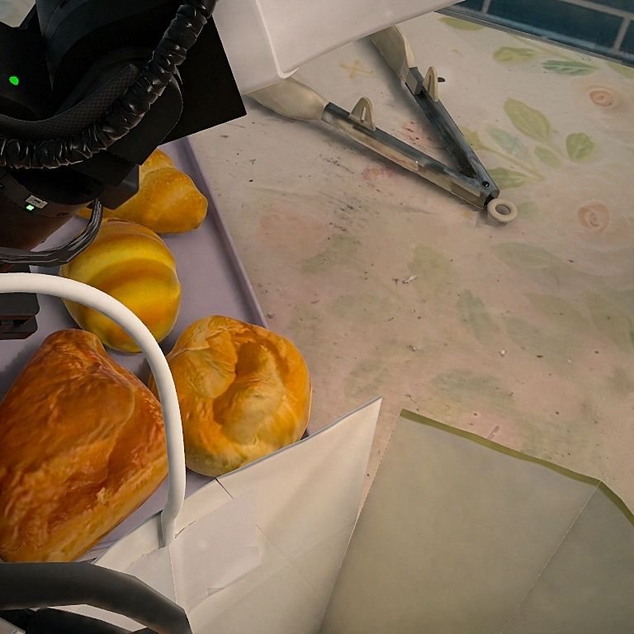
Of the surface at x=315, y=440 and the surface at x=153, y=333, the shallower in depth is the surface at x=315, y=440.
The distance between the lens and the surface at x=0, y=46 is 40 centimeters.
The distance from the camera to the surface at x=188, y=568 comes out to 27 centimeters.
